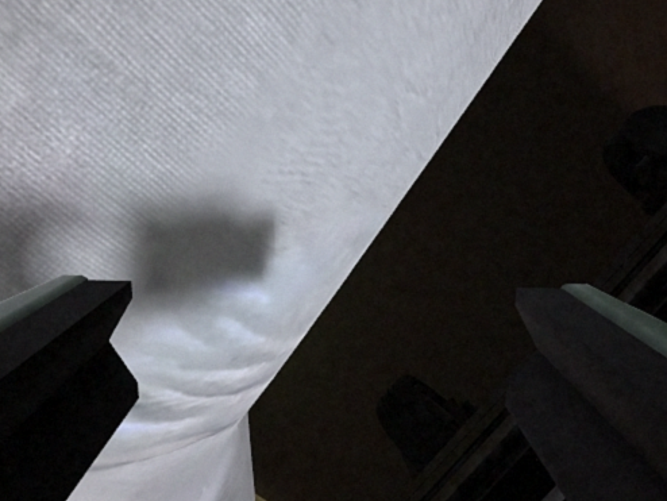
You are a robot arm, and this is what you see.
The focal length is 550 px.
the spot at pixel (187, 224) depth value (inches)	6.0
closer to viewer the spot at pixel (615, 363) vs the spot at pixel (651, 238)	spot at pixel (615, 363)
the spot at pixel (556, 400) distance from lens (inches)	3.2
camera-to-spot at pixel (199, 485) distance (inches)	9.0
depth of the spot at pixel (46, 131) (inches)	5.3
range to the spot at pixel (639, 365) (inches)	2.4
point-to-point distance the spot at pixel (615, 363)–the spot at pixel (639, 365) (inches)	0.1
